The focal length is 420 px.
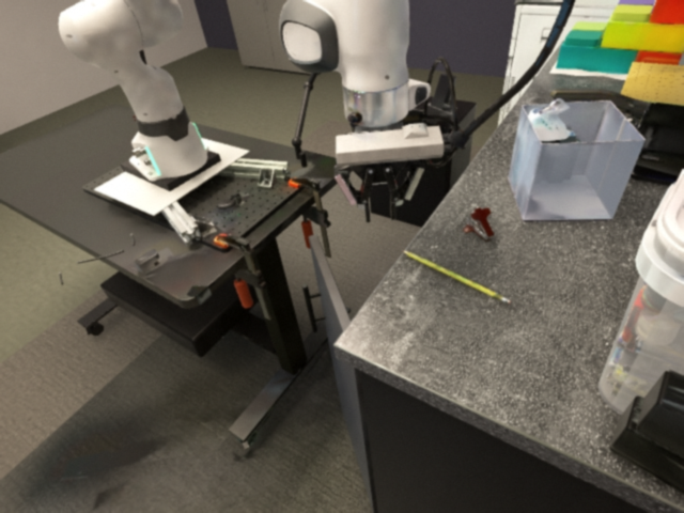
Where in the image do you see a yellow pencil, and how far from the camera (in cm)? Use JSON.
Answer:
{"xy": [475, 284], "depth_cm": 64.3}

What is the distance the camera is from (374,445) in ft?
2.565

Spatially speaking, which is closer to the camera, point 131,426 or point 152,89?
point 152,89

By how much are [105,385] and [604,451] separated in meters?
1.680

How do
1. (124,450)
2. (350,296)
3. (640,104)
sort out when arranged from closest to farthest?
(640,104), (124,450), (350,296)

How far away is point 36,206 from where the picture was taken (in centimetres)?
115.9

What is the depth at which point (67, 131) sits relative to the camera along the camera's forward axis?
5.022 ft

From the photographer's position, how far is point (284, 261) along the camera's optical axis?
203.8 cm

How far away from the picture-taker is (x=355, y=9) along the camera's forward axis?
0.470 meters

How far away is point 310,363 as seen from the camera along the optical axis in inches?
62.53

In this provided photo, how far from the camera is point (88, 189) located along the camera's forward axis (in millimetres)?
1176

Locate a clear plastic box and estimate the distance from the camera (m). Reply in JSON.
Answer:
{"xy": [596, 160], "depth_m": 0.660}

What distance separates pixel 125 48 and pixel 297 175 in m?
0.478

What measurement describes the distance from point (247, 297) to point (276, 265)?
0.153 metres

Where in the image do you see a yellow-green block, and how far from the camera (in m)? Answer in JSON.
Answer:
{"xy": [625, 19], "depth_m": 1.115}

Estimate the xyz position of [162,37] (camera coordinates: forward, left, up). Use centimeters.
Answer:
(91.7, 39.1, 47.7)

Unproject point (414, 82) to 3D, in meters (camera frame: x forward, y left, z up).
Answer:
(0.582, -0.100, 0.241)

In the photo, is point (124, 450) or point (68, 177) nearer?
point (68, 177)

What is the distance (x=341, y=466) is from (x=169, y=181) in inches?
38.34

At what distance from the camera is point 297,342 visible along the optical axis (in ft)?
4.607
